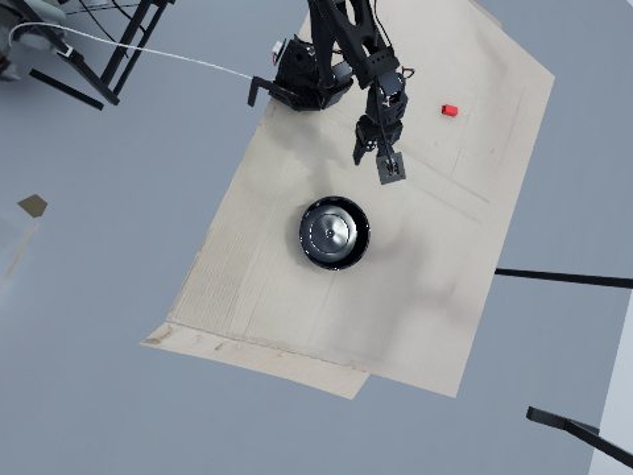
<question>Let me know the depth of the black round container near x=347, y=239.
a) 135.4 cm
b) 289.5 cm
c) 63.4 cm
d) 29.6 cm</question>
<answer>c</answer>
<question>How distant is the black round container near x=347, y=239 from the surface at x=443, y=128?
a) 71.0 cm
b) 36.3 cm
c) 139.0 cm
d) 18.5 cm</question>
<answer>b</answer>
<question>For the surface at x=274, y=185 and the surface at x=460, y=50, which is farther from the camera?
a) the surface at x=274, y=185
b) the surface at x=460, y=50</question>
<answer>b</answer>
<question>What is the distance between the camera and the surface at x=443, y=128?
a) 70.0 cm
b) 152.9 cm</question>
<answer>a</answer>
